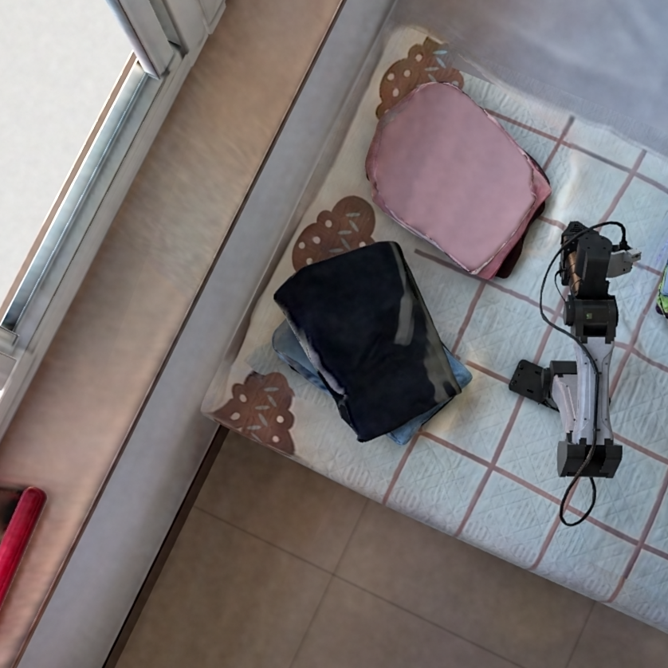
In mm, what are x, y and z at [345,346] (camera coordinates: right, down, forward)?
(23, 24, 2141)

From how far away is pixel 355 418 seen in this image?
6.984ft

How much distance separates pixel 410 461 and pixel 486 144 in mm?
671

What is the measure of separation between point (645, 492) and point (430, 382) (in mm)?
494

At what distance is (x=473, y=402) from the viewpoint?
2.243m

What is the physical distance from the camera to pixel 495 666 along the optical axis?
103.71 inches

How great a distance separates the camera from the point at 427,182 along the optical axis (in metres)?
2.265

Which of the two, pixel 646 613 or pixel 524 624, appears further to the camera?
pixel 524 624

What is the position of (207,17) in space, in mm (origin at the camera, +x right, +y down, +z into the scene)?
(-216, -541, 1869)

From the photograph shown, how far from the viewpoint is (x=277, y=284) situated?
2.319 m

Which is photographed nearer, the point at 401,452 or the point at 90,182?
the point at 90,182

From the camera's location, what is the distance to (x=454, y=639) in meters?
2.650

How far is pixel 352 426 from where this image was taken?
2.139m

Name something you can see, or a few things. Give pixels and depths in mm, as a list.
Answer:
- folded dark garment [385, 358]: 2130 mm

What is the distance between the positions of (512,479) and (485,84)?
84.7 cm

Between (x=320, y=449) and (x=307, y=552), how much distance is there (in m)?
0.554

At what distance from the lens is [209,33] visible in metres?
1.919

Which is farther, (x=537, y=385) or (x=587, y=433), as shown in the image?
(x=537, y=385)
